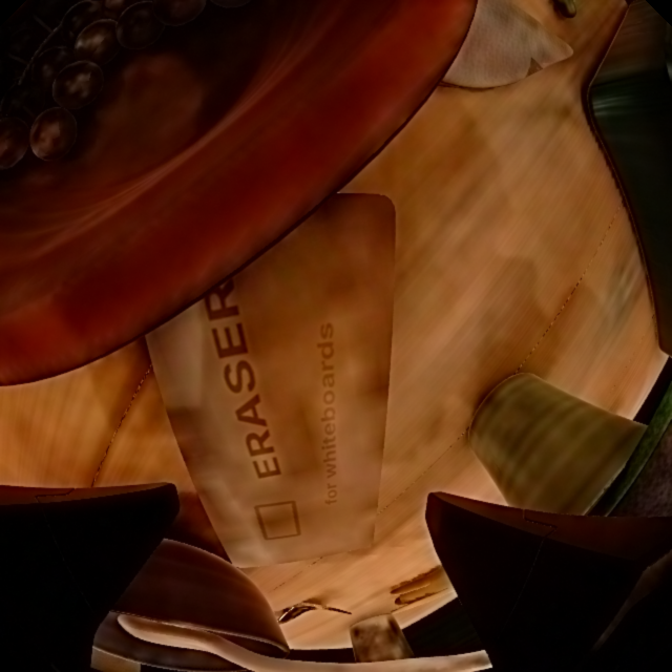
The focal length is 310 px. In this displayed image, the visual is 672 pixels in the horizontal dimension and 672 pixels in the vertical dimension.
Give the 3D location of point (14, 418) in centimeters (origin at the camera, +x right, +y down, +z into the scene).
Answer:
(-15.8, 4.1, 9.3)

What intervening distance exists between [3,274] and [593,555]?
0.10 m

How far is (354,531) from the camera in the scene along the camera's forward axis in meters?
0.10

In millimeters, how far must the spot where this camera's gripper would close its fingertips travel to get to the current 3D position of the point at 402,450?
80

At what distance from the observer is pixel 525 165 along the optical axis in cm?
11.2

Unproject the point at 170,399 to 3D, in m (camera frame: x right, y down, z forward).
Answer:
(-0.040, 0.015, 0.067)

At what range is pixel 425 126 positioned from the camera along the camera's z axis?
0.10 metres

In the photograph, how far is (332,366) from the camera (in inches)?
2.93

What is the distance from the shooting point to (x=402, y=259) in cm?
11.5

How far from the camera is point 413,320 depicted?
125 millimetres

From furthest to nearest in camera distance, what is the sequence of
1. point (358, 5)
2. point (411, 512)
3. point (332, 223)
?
point (411, 512) → point (332, 223) → point (358, 5)

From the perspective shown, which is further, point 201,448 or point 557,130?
point 557,130

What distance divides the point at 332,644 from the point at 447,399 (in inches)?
16.58

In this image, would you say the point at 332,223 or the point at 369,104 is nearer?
the point at 369,104

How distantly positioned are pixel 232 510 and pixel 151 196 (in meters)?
0.09

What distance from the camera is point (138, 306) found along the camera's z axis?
1.24 inches

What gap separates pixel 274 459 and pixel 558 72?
223mm

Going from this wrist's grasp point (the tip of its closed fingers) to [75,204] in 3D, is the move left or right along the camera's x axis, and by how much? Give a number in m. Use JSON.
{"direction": "left", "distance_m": 0.056}

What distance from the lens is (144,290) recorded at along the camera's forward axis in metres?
0.03

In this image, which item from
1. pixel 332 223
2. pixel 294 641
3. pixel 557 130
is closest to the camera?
pixel 332 223

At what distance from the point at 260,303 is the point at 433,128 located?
0.314 feet

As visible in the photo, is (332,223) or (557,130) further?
(557,130)

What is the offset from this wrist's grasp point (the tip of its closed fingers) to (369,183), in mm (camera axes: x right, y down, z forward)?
(24, -106, 15)

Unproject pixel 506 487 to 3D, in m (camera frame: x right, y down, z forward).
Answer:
(0.079, 0.071, 0.120)

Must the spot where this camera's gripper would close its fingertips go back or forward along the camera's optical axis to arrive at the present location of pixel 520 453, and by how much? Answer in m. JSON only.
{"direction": "forward", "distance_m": 0.029}

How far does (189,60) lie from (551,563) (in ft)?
0.49

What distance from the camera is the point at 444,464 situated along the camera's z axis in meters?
0.17
